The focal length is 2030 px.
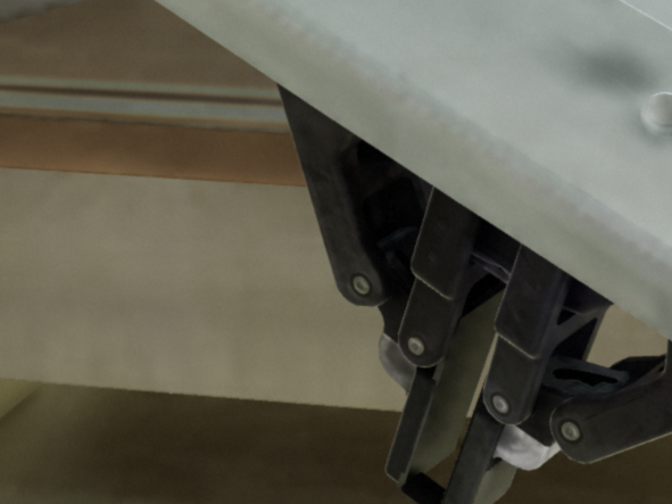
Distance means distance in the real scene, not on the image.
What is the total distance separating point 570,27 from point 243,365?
34.3 cm

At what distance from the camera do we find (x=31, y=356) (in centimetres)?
65.1

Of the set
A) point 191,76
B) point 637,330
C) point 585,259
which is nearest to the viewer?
point 585,259

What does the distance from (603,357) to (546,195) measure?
1.074 feet

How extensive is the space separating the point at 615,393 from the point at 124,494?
0.313 metres

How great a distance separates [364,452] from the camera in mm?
759

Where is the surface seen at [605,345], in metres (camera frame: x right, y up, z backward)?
(0.082, -0.028, -0.616)

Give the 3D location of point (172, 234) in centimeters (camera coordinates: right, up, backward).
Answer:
(-5.1, 0.5, -63.4)

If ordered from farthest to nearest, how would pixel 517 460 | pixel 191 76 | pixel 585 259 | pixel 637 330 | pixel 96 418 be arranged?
pixel 96 418
pixel 191 76
pixel 637 330
pixel 517 460
pixel 585 259

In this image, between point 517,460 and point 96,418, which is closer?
point 517,460

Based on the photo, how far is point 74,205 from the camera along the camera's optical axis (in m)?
0.637

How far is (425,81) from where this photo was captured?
0.304 metres

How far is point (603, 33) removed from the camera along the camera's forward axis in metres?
0.308

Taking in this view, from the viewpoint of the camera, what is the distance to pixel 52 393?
2.702 feet

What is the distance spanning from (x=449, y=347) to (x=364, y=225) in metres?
0.033

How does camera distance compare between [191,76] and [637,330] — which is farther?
[191,76]

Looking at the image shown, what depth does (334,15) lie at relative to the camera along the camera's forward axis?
0.312m

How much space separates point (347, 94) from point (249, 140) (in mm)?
286

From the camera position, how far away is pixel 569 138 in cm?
29.7

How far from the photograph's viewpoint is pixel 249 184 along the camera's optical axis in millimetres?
626

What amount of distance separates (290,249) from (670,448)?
218mm

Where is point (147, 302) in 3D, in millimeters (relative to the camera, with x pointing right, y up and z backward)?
(-60, -16, -640)
